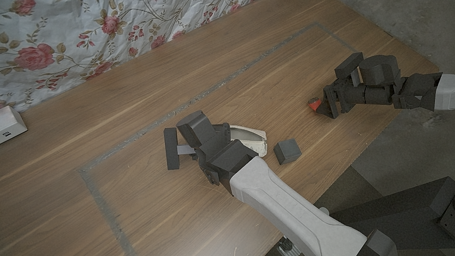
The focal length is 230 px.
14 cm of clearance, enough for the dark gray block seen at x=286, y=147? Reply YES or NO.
YES.
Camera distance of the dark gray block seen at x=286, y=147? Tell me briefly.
I'd say 65.5 cm.
